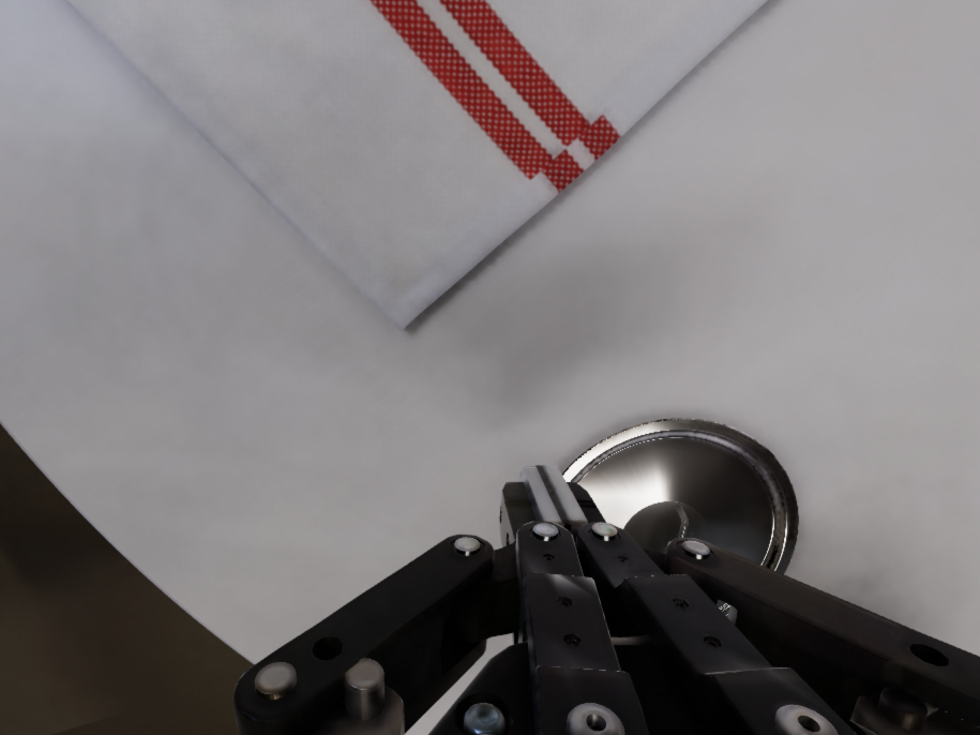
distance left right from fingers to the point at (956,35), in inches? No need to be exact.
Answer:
5 in to the right.
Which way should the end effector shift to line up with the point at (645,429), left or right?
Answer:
Right.
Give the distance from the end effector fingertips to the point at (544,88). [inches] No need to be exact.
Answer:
Roughly 5 in.
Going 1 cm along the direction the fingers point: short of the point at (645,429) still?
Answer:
Yes.
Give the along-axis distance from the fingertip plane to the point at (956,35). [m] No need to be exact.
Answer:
Roughly 0.03 m.
